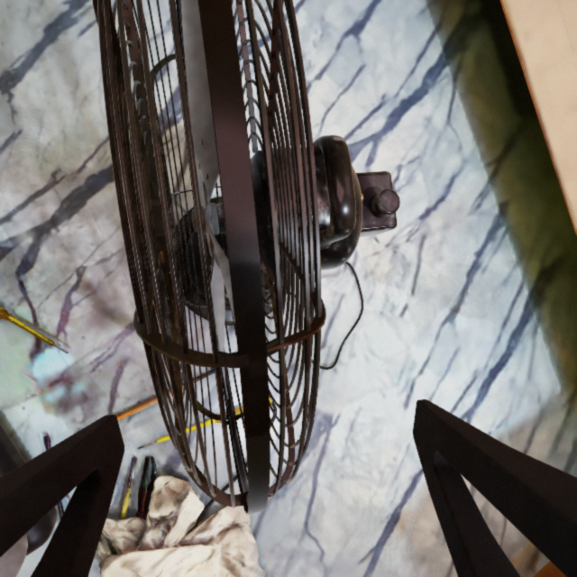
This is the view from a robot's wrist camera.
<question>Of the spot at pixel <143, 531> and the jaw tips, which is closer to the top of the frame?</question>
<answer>The jaw tips are nearer the top of the frame than the spot at pixel <143, 531>.</answer>
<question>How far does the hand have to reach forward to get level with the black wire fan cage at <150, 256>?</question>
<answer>Looks like 4.1 centimetres.</answer>
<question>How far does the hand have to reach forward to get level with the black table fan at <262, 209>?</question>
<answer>Looks like 21.0 centimetres.</answer>
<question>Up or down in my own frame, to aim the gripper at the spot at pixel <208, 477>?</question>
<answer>For pointing at the spot at pixel <208, 477>, the required vertical shift in gripper coordinates is down.</answer>
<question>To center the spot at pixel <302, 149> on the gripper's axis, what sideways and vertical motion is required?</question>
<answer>The alignment correction needed for the spot at pixel <302, 149> in the tool frame is 1.5 centimetres to the right and 7.5 centimetres up.</answer>
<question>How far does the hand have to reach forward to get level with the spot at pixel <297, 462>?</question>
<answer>Looks like 5.1 centimetres.</answer>
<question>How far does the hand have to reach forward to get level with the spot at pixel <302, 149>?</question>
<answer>Looks like 8.3 centimetres.</answer>
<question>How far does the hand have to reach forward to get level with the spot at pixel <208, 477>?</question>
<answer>Looks like 4.7 centimetres.</answer>
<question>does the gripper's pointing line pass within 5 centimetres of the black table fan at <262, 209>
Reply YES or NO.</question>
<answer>YES</answer>
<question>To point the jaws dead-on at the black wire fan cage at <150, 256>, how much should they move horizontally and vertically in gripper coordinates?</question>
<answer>You'd move 4.2 centimetres to the left and 4.0 centimetres up.</answer>
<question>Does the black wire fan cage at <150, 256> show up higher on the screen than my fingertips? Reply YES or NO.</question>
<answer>YES.</answer>
